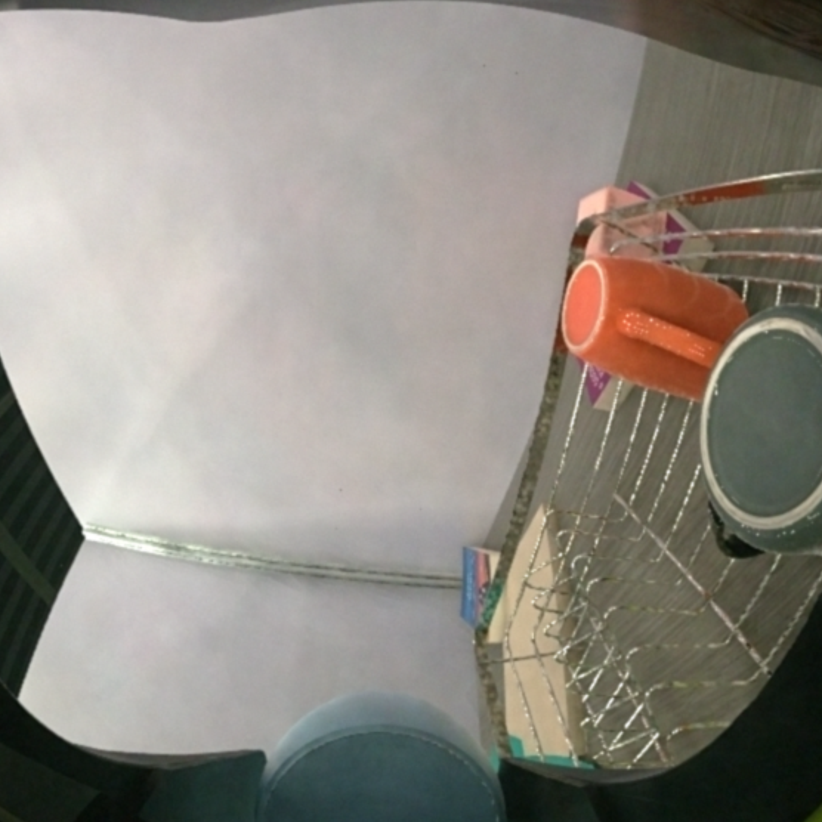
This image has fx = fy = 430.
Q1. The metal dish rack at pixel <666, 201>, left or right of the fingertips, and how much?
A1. right: 14.1 centimetres

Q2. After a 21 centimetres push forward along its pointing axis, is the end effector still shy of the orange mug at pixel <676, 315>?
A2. no

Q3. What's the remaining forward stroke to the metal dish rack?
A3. 9.2 centimetres

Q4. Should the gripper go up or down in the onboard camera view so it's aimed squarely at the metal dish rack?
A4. up

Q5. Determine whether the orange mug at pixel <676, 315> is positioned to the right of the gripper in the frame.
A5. yes

